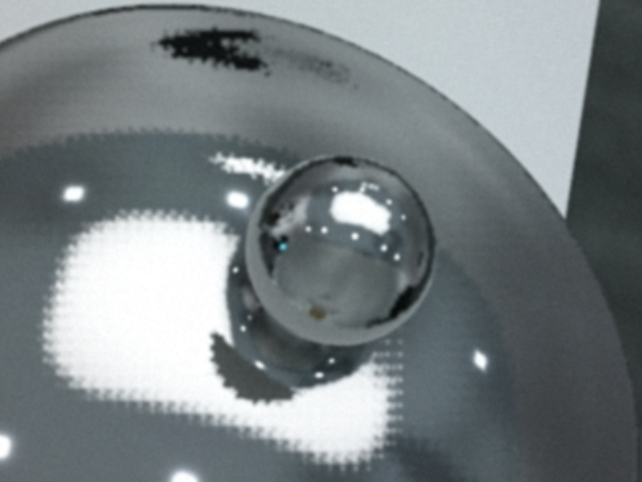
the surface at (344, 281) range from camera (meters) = 0.587
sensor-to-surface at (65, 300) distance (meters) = 0.610
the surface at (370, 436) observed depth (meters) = 0.613
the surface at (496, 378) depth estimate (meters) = 0.629
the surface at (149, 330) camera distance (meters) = 0.609
